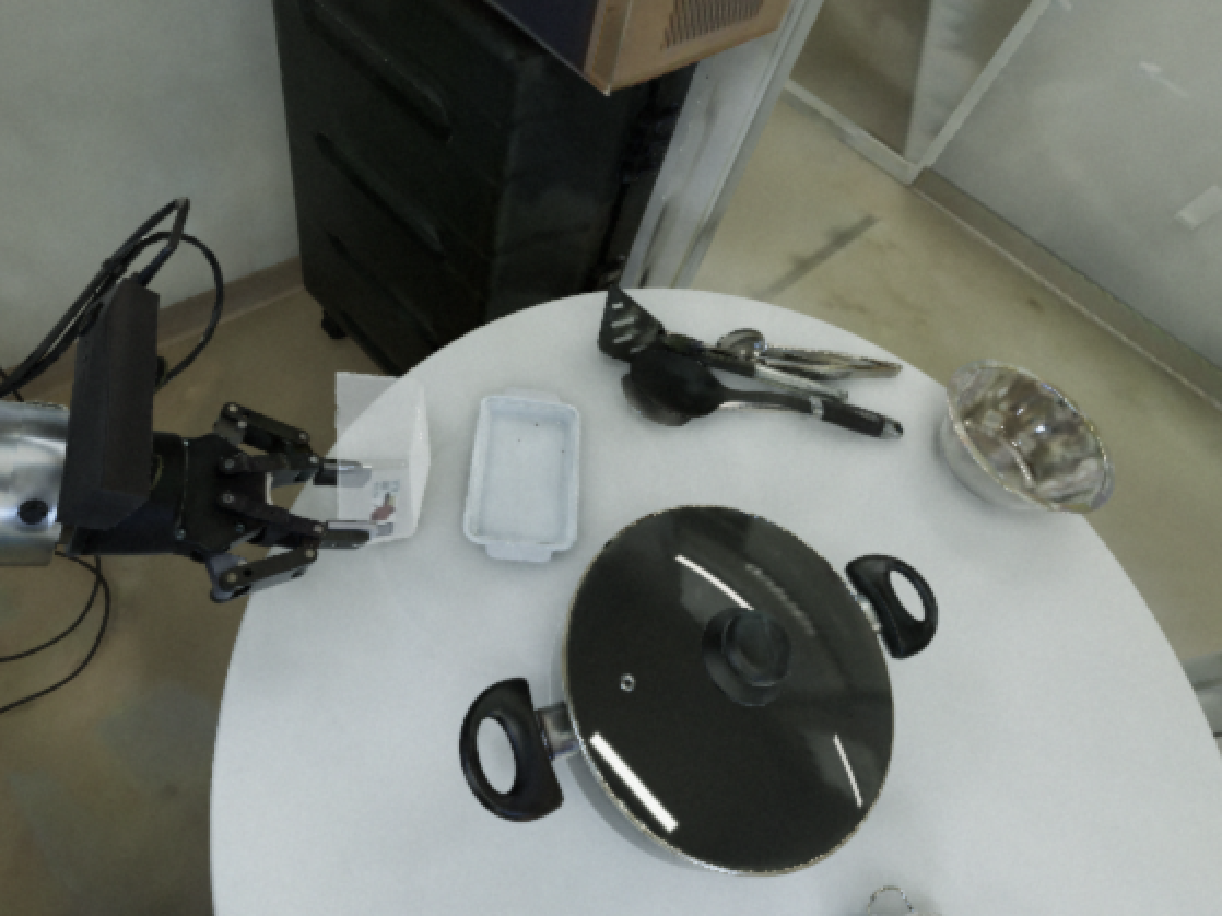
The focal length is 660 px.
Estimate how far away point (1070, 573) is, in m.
0.723
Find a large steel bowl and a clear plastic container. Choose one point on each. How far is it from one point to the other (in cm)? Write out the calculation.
Large steel bowl: at (987, 423), depth ≈ 81.7 cm
Clear plastic container: at (377, 488), depth ≈ 47.7 cm
Gap in the image plane ≈ 63.9 cm
Depth gap = 81.7 - 47.7 = 34.0 cm
Total distance = √(gap in the image plane² + depth gap²) = √(63.9² + 34.0²) = 72.4 cm
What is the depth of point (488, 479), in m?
0.619
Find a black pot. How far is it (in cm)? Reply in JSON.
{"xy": [545, 724], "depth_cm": 42.4}
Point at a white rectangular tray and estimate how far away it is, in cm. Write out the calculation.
Location: (543, 495)
Edges: (470, 471), (579, 477)
Size in pixels = √((579 - 470)² + (477 - 471)²) = 109 px
Actual size ≈ 10.0 cm
Distance = focal length · actual size / size in pixels = 660 · 10.0 / 109 = 60.6 cm
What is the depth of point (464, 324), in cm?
106.4
